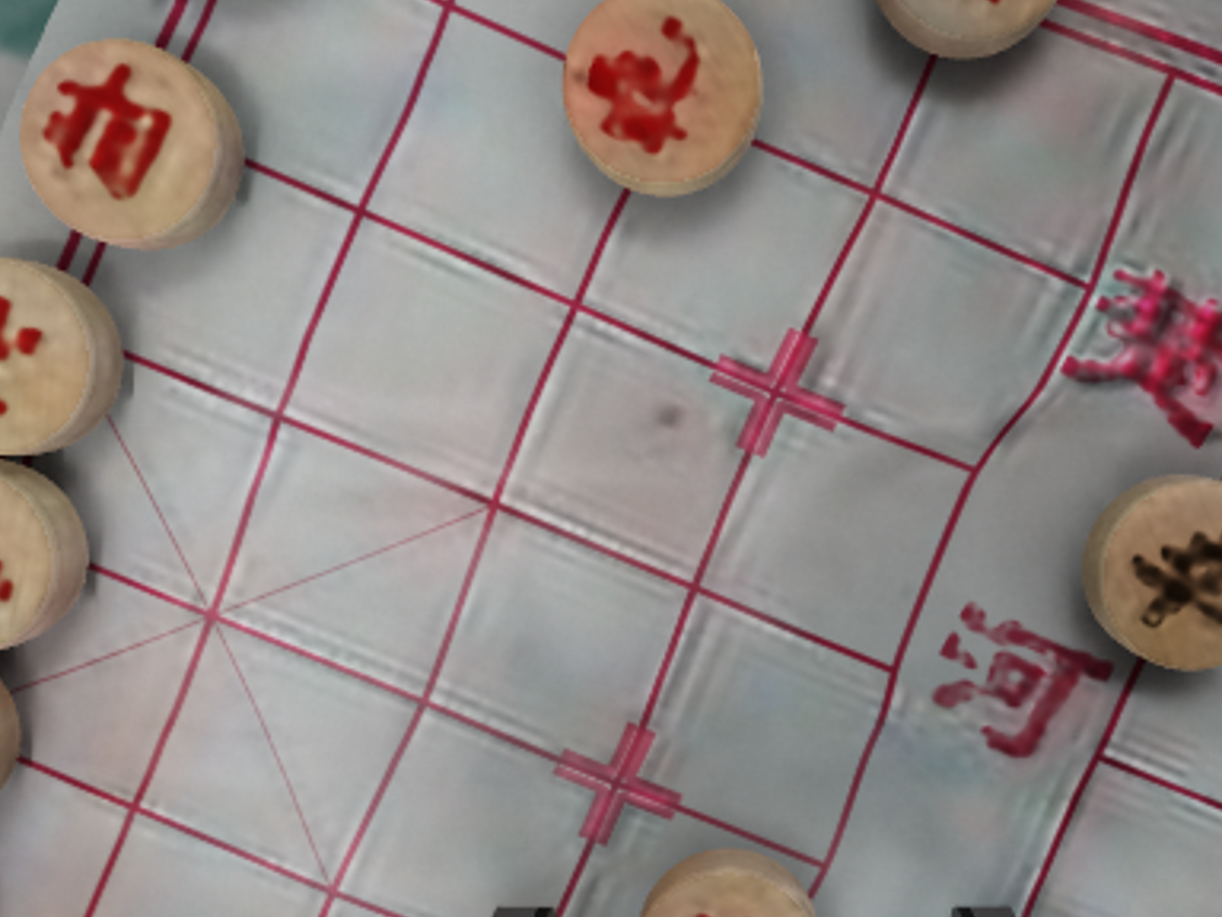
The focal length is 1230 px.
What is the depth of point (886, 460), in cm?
16.3
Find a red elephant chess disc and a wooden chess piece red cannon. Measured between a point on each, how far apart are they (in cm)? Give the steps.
Red elephant chess disc: pixel (112, 163), depth ≈ 15.0 cm
Wooden chess piece red cannon: pixel (644, 93), depth ≈ 14.9 cm
Difference across the image ≈ 6.5 cm
Depth difference = 15.0 - 14.9 = 0.1 cm
Straight-line distance = sqrt(difference across the image^2 + depth difference^2) = sqrt(6.5^2 + 0.1^2) = 6.5 cm
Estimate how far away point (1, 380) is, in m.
0.152
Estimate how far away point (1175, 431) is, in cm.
16.3
